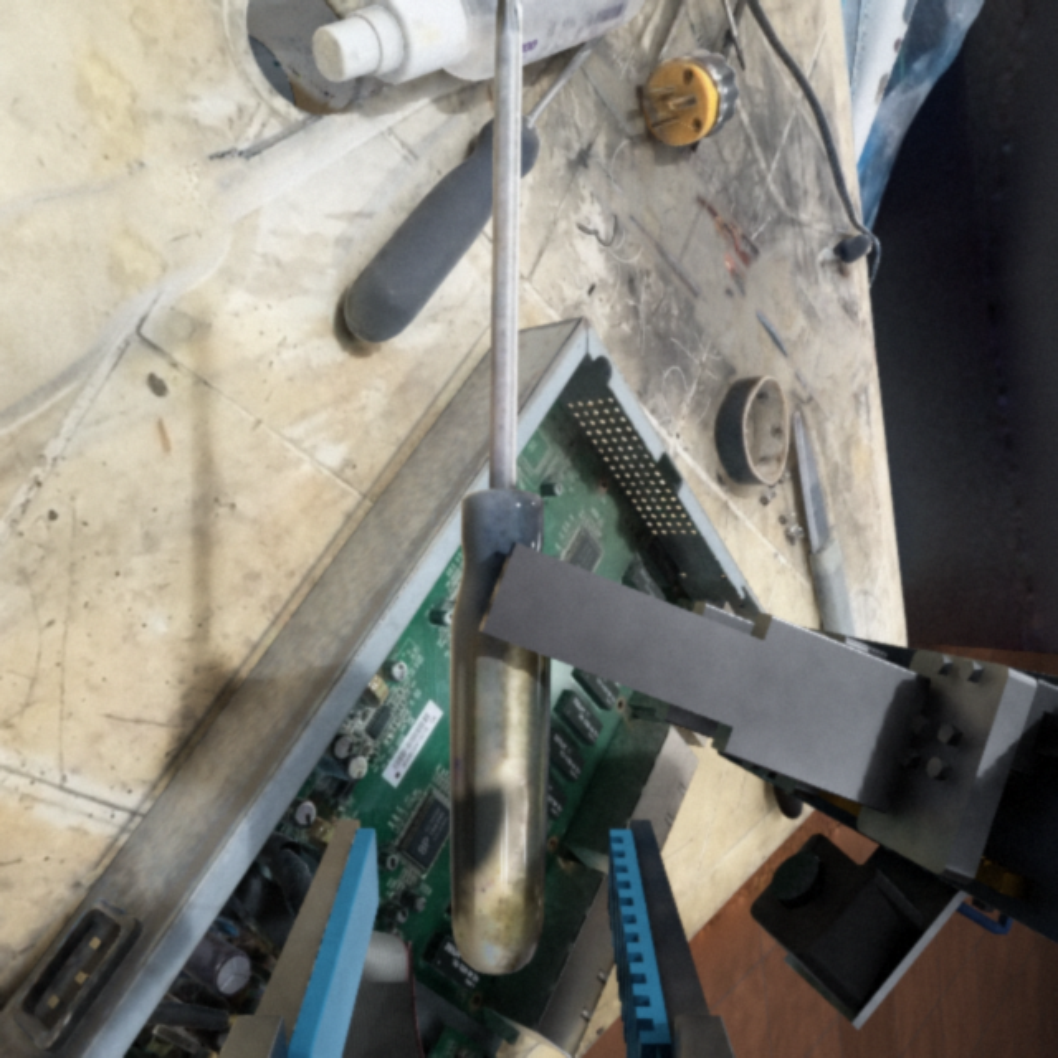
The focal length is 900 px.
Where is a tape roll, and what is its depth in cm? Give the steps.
Location: (736, 414)
Endpoints: (752, 376), (752, 485)
Span in the image = 485 - 376 = 109 px
Real span ≈ 5.5 cm
Depth = focal length × real span / span in the image = 900 × 5.5 / 109 = 45.4 cm
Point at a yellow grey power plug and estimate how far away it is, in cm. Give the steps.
Location: (695, 93)
Endpoints: (643, 113), (735, 82)
Span in the image = √((735 - 643)² + (113 - 82)²) = 97 px
Real span ≈ 4.2 cm
Depth = focal length × real span / span in the image = 900 × 4.2 / 97 = 39.0 cm
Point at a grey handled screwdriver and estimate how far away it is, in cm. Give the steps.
Location: (457, 210)
Endpoints: (410, 214), (461, 257)
Span in the image = √((461 - 410)² + (257 - 214)²) = 67 px
Real span ≈ 2.2 cm
Depth = focal length × real span / span in the image = 900 × 2.2 / 67 = 29.6 cm
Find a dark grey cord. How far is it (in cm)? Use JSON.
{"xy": [853, 247], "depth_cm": 53.5}
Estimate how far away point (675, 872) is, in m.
0.430
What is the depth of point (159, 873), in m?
0.225
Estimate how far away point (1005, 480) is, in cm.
174.6
